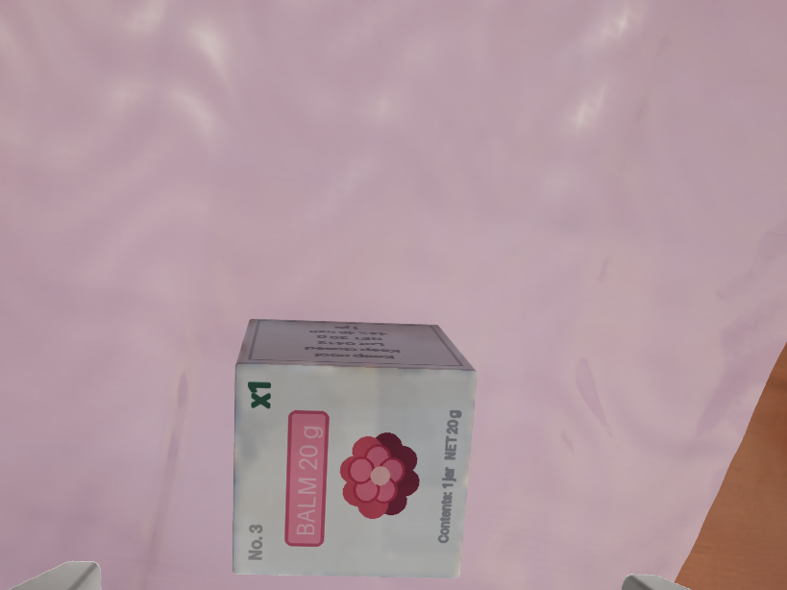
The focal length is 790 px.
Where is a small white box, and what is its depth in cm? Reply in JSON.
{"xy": [383, 395], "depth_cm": 14.7}
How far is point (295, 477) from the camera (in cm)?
15.0
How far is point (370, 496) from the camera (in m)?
0.152
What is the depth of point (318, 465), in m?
0.150
